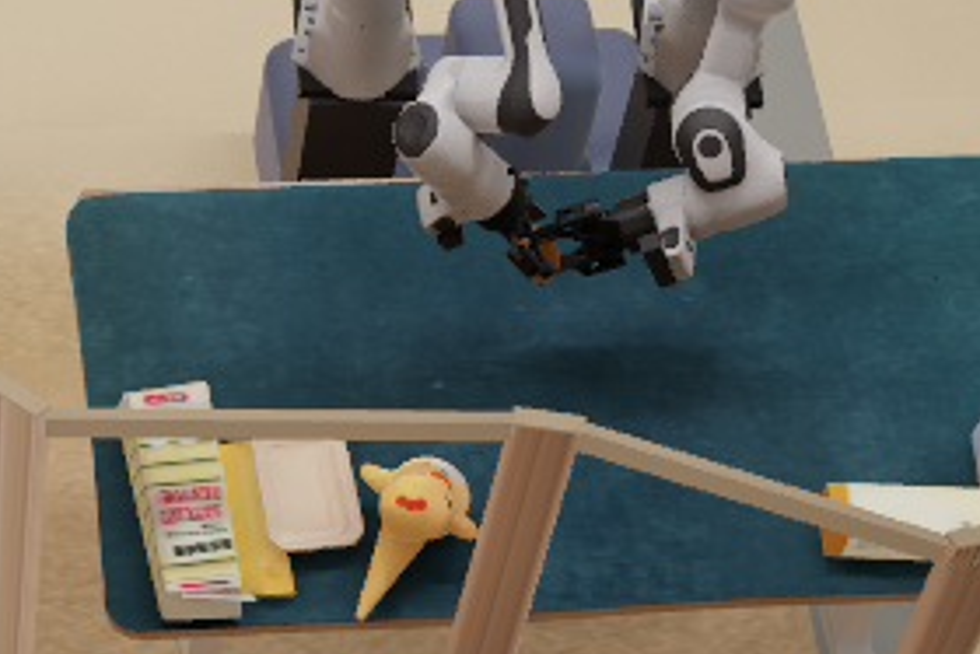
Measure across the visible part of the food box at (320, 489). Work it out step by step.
Real size: about 12.1 cm
Edge pixels: (262, 501), (352, 484)
Apparent size = sqrt((352 - 262)^2 + (501 - 484)^2) = 92 px
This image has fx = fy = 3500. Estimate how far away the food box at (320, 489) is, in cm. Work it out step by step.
Depth = focal length * real size / apparent size = 3500 * 12.1 / 92 = 460.3 cm
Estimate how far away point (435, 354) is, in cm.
472.0
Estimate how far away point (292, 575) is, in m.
4.49
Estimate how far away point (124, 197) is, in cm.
482.6
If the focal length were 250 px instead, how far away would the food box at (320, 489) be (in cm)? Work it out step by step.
Depth = focal length * real size / apparent size = 250 * 12.1 / 92 = 32.9 cm
